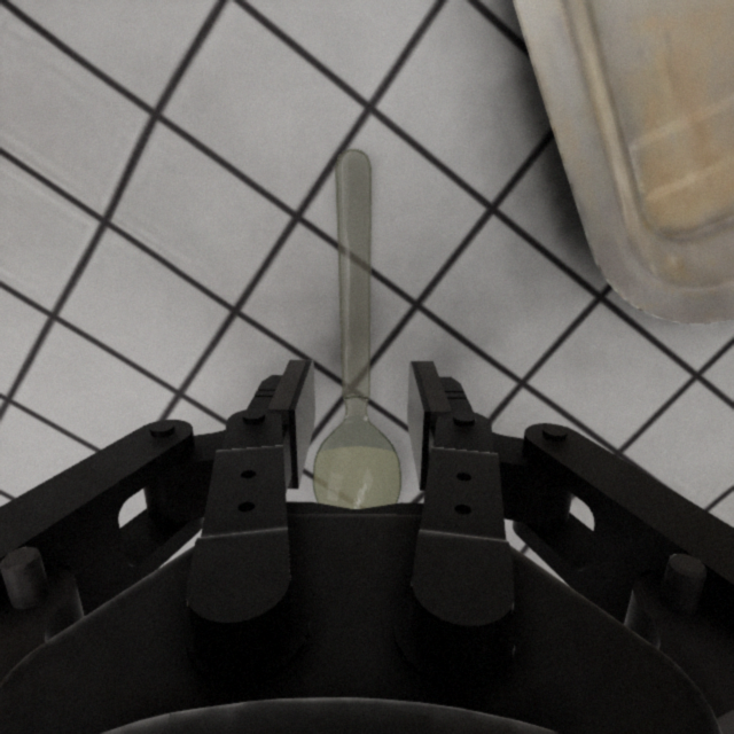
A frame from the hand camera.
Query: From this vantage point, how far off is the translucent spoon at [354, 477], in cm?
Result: about 19.7 centimetres
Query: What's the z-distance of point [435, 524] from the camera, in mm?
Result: about 77 millimetres
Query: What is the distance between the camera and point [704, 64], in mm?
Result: about 147 millimetres
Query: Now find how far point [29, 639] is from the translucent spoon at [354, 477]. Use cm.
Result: about 13.1 centimetres
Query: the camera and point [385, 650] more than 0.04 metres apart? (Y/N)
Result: Y
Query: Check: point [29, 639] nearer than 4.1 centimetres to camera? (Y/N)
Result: N
